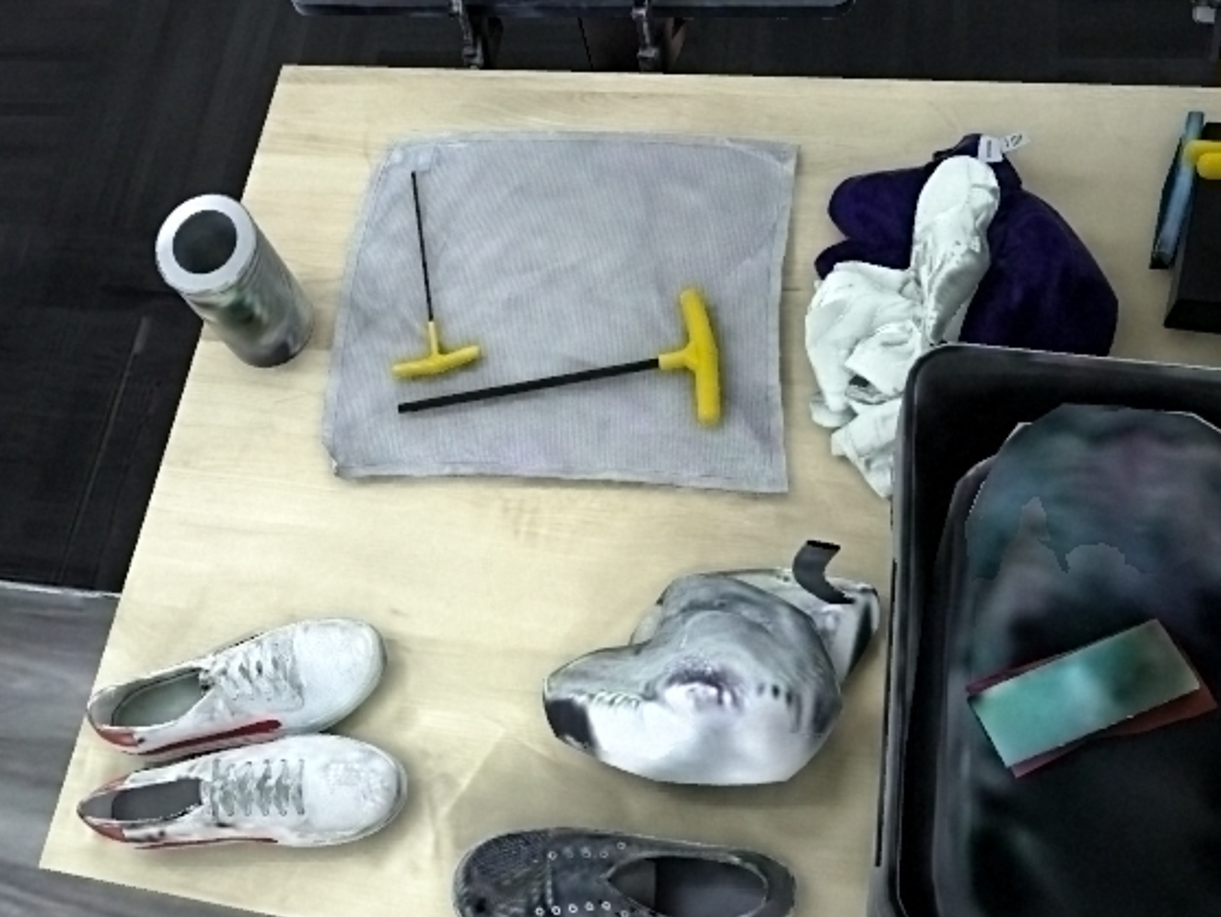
**How wide should I open the fingers to get around the white shoe @ x=335, y=806? No need to be exact.**
The white shoe @ x=335, y=806 measures 7 centimeters across.

**longest dimension the white shoe @ x=335, y=806
No need to be exact.**
Measured along its longest side, the white shoe @ x=335, y=806 is about 25 centimeters.

**Taking depth into account, what's the distance between the grey towel @ x=539, y=283 and the white cloth @ x=937, y=289? No need to be exact.**
Going straight from the grey towel @ x=539, y=283 to the white cloth @ x=937, y=289 covers 36 centimeters.

